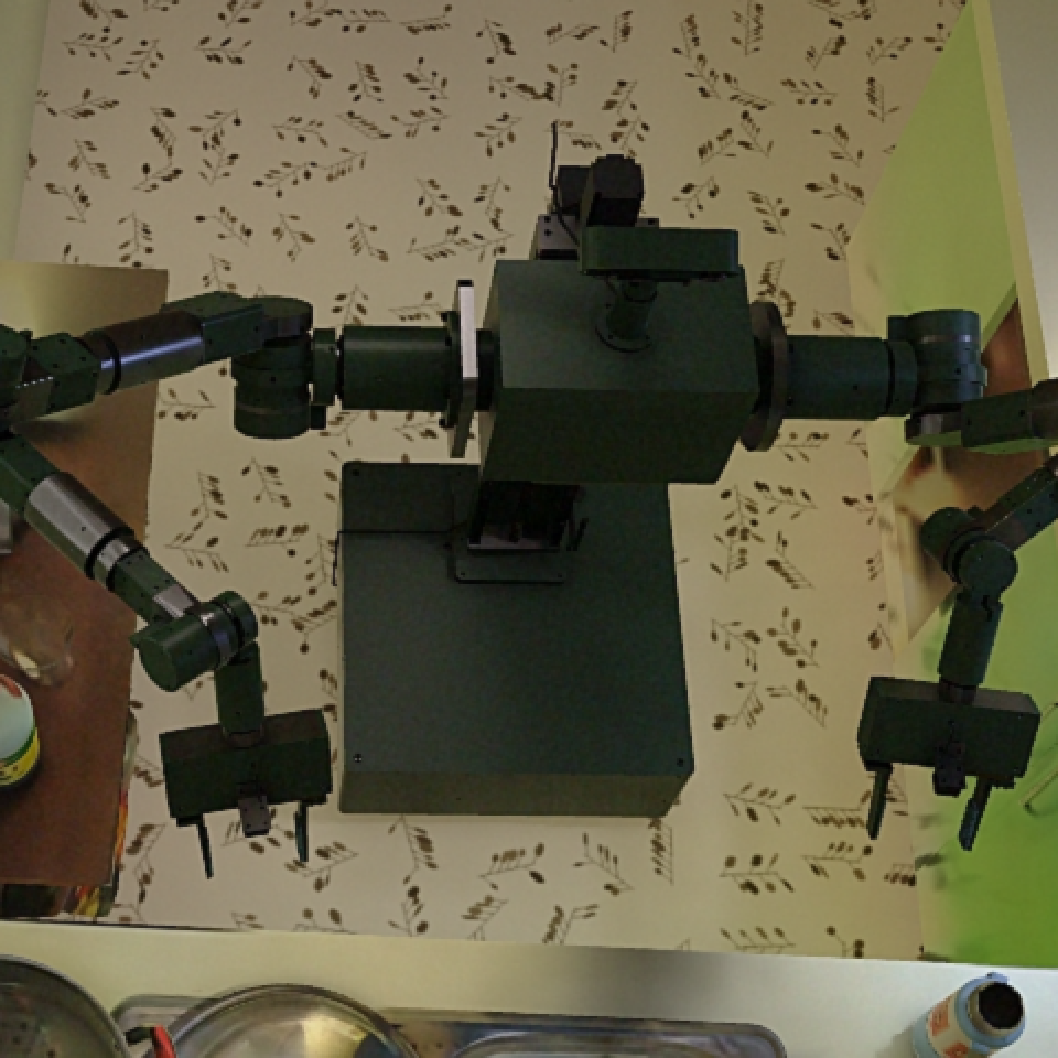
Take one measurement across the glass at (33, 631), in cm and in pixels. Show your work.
Real span ≈ 8.9 cm
Opposite edges: (16, 667), (51, 597)
Span in pixels = √((51 - 16)² + (667 - 597)²) = 78 px
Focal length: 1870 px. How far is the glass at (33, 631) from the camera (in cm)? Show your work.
Depth = focal length · real span / span in pixels = 1870 · 8.9 / 78 = 213.4 cm
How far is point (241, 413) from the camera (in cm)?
203.8
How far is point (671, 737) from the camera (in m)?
2.737
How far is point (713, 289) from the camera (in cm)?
200.4
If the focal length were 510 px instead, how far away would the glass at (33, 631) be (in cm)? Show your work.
Depth = focal length · real span / span in pixels = 510 · 8.9 / 78 = 58.2 cm
